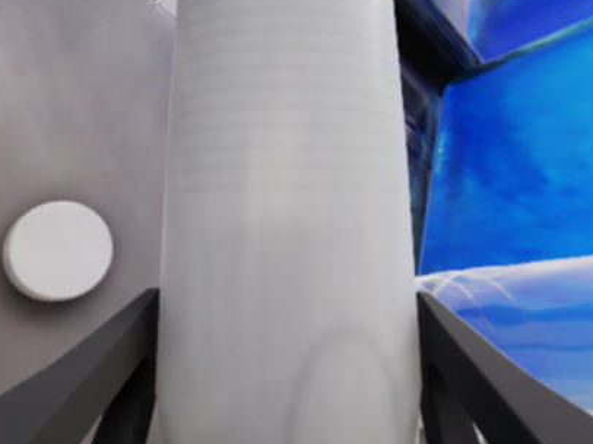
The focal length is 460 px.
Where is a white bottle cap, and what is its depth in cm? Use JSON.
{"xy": [75, 249], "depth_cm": 21.9}
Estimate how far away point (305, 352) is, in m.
0.085
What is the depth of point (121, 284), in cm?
24.2
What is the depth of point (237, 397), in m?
0.084
